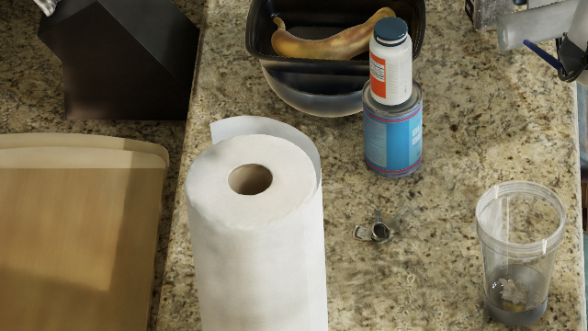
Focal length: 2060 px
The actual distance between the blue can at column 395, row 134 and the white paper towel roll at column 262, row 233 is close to 42 centimeters.
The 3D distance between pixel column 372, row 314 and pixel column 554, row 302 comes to 21 centimeters.
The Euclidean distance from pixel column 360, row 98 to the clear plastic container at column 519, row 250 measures 40 centimeters.
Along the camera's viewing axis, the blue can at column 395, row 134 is 251 centimeters out.
